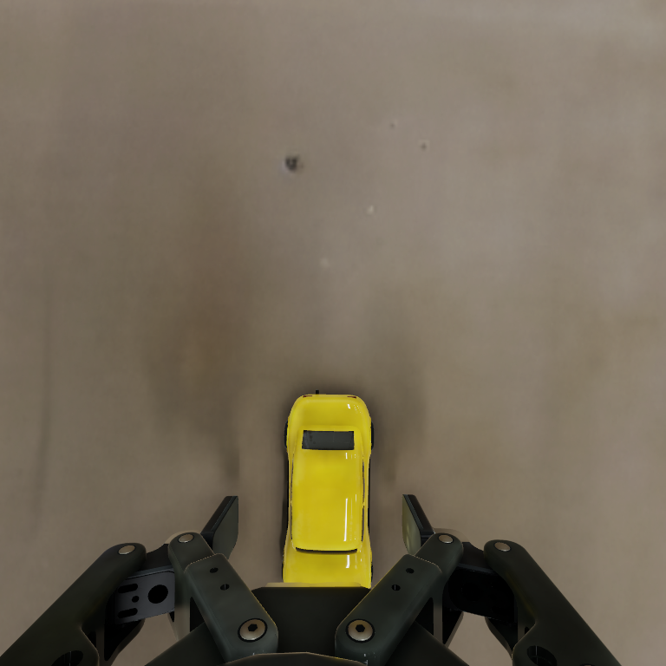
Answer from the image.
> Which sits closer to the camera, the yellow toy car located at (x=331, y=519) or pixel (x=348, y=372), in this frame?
The yellow toy car located at (x=331, y=519).
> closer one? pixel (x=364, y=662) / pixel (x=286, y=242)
Pixel (x=364, y=662).
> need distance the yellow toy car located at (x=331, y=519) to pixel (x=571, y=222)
8.0 inches.
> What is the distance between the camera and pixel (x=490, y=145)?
7.9 inches.
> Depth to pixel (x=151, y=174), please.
8.0 inches.
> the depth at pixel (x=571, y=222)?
7.8 inches.
